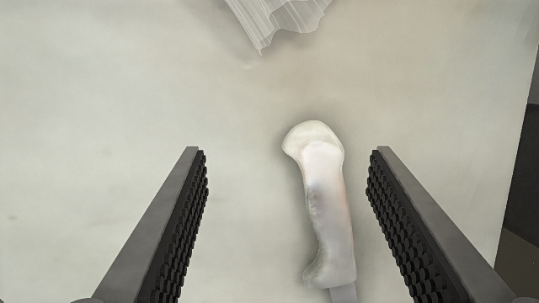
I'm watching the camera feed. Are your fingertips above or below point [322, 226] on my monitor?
Above.
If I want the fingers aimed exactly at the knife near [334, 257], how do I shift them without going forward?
41 mm to the right; 118 mm down.
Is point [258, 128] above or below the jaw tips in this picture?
Above.
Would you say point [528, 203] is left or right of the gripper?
Right.
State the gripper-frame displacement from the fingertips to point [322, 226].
31 mm to the right; 93 mm down; 87 mm forward.
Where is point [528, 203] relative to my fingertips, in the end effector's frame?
253 mm to the right; 137 mm down; 185 mm forward.
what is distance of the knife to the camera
Approximately 275 mm.
